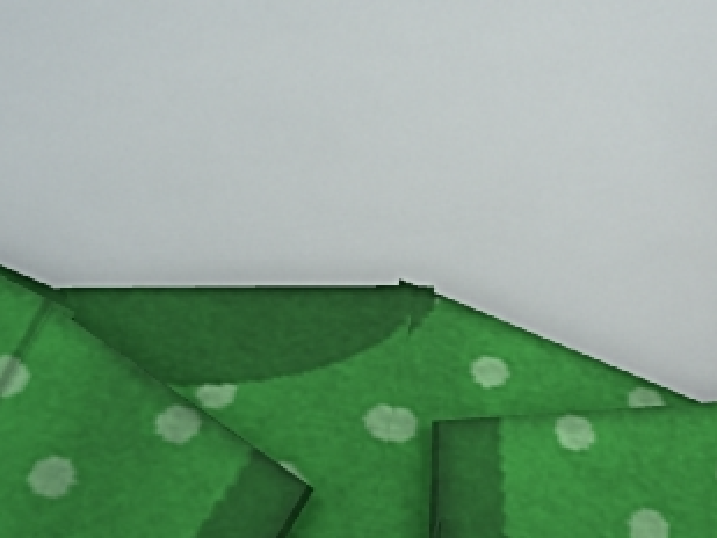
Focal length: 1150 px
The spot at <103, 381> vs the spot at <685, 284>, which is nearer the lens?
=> spot at <103, 381>
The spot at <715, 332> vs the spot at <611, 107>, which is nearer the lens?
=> spot at <715, 332>
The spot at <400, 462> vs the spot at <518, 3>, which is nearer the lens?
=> spot at <400, 462>
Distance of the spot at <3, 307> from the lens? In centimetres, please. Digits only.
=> 25.1
